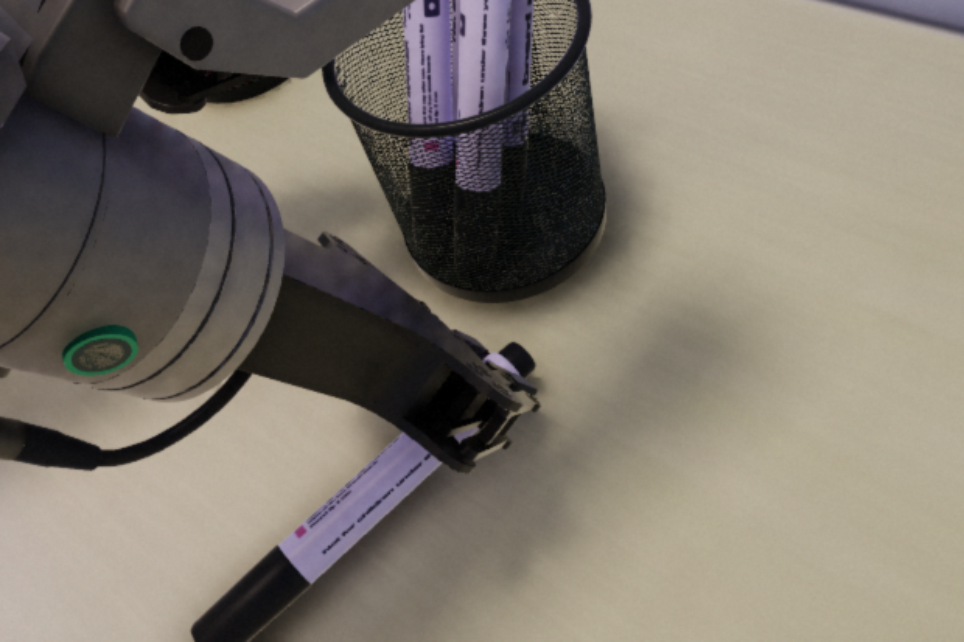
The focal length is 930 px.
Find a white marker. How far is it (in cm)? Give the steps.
Pixel: (328, 532)
Edges: (342, 486), (376, 523)
Size in pixels = √((376 - 342)² + (523 - 486)²) = 50 px
Real size ≈ 1.7 cm
Distance from the camera = focal length · real size / size in pixels = 930 · 1.7 / 50 = 31.6 cm
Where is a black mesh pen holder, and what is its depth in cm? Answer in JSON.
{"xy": [551, 269], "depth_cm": 36.9}
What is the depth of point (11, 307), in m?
0.154
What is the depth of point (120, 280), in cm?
16.5
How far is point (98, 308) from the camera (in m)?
0.165
